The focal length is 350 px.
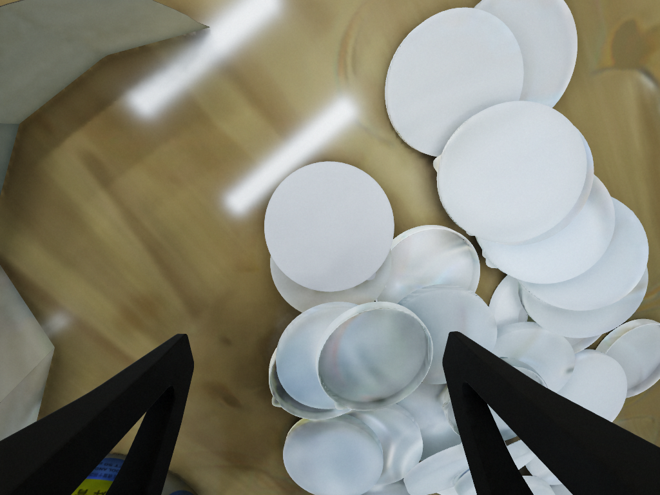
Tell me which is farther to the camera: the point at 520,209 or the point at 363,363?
the point at 363,363

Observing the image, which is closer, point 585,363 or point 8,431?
point 8,431

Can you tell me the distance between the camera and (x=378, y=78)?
0.142 metres

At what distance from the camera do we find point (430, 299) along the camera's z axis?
0.161m

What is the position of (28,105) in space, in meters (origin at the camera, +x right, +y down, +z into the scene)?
(-0.104, -0.049, 0.118)

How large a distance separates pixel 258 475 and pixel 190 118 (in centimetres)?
19.3

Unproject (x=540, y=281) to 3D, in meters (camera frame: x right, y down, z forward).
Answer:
(0.093, 0.015, 0.152)

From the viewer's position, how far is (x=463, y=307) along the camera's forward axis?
163 millimetres

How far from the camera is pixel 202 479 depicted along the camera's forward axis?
19.3cm

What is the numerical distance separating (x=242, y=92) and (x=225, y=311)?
0.097 metres

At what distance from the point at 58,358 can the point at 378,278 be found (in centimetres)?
15.0

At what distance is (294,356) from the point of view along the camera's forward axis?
6.09 inches

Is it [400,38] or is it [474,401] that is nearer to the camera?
[474,401]

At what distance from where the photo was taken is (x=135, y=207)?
14.2 centimetres

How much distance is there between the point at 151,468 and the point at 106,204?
102mm

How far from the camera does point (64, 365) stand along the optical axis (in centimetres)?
15.8

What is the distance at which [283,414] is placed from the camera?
0.617 feet
